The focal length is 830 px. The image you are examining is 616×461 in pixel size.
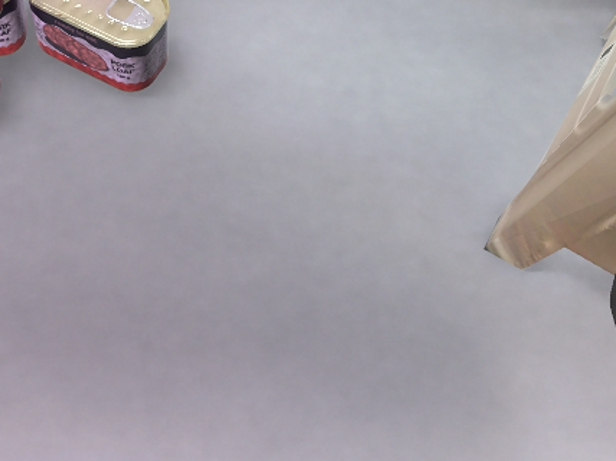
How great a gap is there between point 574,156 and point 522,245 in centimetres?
7.8

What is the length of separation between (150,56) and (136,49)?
0.76 inches

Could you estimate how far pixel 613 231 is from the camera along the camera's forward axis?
534 millimetres

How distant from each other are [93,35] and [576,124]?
328 mm

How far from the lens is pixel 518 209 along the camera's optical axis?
0.572 meters

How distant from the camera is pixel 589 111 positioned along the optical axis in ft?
1.754

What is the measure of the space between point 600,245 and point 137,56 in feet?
1.103

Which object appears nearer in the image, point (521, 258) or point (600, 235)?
point (600, 235)

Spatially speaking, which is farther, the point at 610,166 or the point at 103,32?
the point at 103,32

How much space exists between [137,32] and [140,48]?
1.1cm

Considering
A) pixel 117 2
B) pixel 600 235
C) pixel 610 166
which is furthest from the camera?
pixel 117 2

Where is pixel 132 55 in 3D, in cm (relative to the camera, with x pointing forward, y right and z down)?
(57.0, -12.1, -12.1)

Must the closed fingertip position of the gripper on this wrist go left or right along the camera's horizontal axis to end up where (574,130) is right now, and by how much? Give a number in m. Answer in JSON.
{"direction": "right", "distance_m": 0.181}

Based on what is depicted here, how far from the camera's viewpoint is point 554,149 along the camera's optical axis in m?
0.564

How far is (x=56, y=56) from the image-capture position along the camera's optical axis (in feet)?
1.993

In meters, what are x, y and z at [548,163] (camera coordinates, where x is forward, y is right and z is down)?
(0.561, 0.161, -0.045)

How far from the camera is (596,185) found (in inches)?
20.29

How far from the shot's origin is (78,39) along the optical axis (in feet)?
1.888

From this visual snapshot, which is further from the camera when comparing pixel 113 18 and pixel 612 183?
pixel 113 18

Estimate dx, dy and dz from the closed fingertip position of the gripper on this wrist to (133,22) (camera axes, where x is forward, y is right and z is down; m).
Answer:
(0.461, -0.111, -0.147)

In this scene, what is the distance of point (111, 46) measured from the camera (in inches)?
22.22

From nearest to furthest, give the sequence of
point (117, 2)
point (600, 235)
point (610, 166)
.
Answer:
point (610, 166) → point (600, 235) → point (117, 2)

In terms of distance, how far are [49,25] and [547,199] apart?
14.11 inches

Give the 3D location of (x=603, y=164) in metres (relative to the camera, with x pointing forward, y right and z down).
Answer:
(0.503, 0.177, -0.039)

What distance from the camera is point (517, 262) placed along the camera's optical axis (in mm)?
591

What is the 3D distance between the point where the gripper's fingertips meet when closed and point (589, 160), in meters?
0.437
